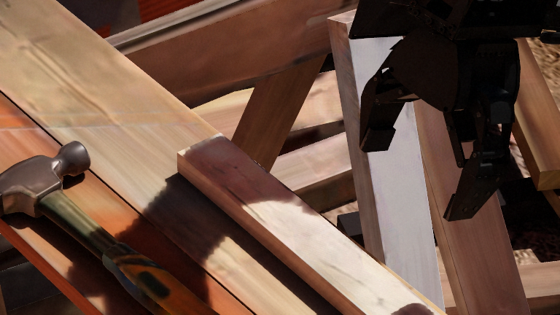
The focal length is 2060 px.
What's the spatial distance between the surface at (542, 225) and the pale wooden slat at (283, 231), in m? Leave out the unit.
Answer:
1.13
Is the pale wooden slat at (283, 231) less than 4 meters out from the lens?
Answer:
Yes
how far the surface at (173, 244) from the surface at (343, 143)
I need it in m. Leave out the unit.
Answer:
1.12
